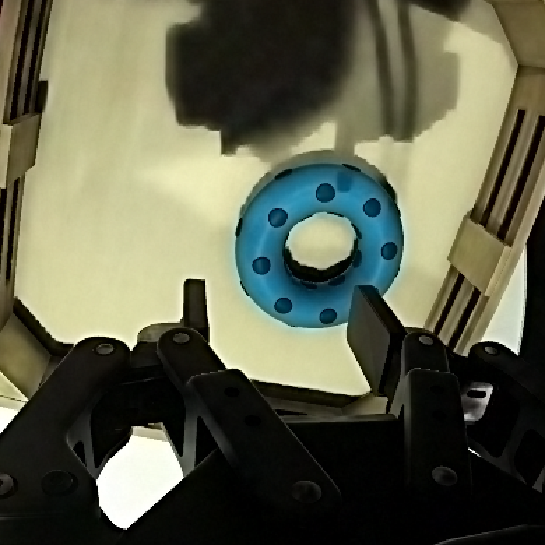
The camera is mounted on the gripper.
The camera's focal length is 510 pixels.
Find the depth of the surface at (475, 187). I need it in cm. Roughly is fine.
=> 30
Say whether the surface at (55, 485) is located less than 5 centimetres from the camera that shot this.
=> No
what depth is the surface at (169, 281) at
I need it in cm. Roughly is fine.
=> 29
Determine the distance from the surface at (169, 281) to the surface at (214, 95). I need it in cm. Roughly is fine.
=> 11
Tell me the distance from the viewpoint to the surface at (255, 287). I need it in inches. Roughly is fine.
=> 11
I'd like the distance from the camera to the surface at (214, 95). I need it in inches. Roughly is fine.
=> 10
